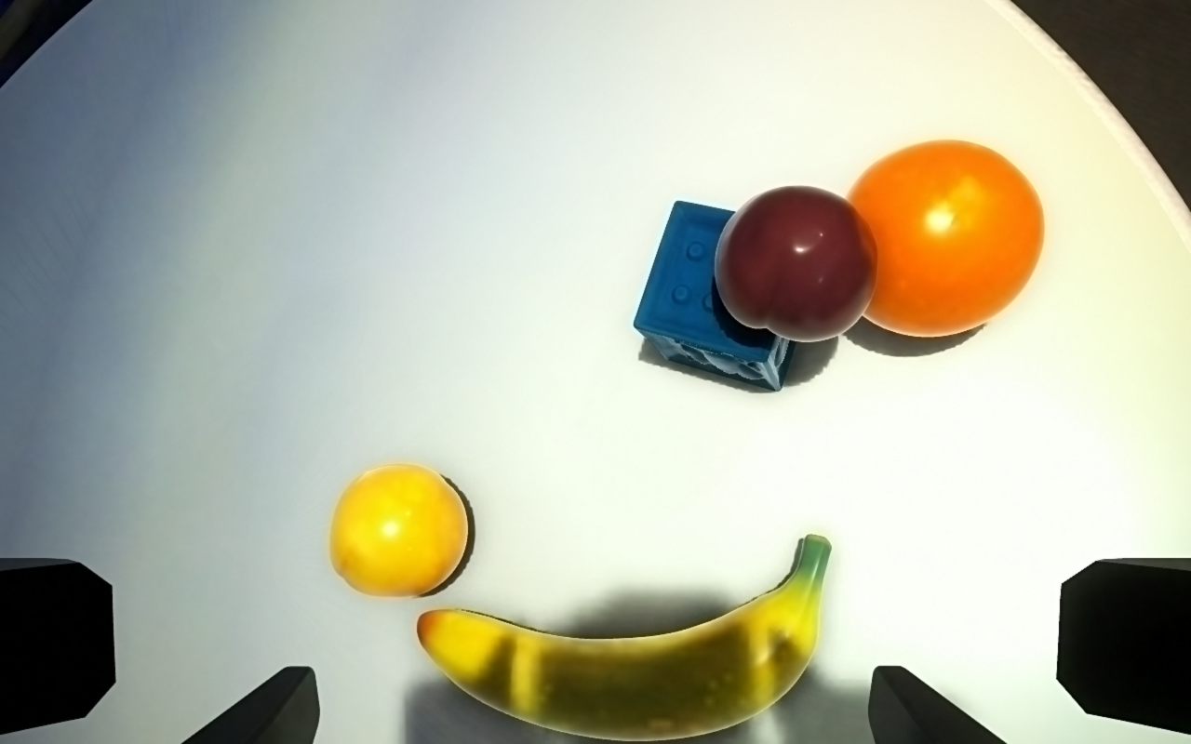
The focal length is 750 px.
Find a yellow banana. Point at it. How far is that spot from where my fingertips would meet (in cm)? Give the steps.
Where the fingertips would meet: pixel (594, 693), depth ≈ 11.7 cm
Yellow banana: pixel (659, 685), depth ≈ 27.4 cm
Forward = object depth - fingertip depth = 27.4 - 11.7 = 15.7 cm
Right of the fingertips ≈ 2.4 cm
Down from the fingertips ≈ 6.5 cm
Distance = √(forward² + right² + down²) = √(15.7² + 2.4² + 6.5²) = 17.2 cm
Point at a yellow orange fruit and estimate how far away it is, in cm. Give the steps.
Location: (398, 546)
Opposite edges: (330, 530), (468, 530)
Apparent size = 468 - 330 = 138 px
True size ≈ 5.8 cm
Depth = focal length · true size / apparent size = 750 · 5.8 / 138 = 31.5 cm
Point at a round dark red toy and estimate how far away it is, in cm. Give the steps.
Location: (768, 257)
Opposite edges: (720, 237), (875, 286)
Apparent size = √((875 - 720)² + (286 - 237)²) = 163 px
True size ≈ 5.2 cm
Depth = focal length · true size / apparent size = 750 · 5.2 / 163 = 23.9 cm
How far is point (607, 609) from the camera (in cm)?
32.3
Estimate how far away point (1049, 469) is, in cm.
28.0
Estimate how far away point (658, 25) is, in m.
0.39
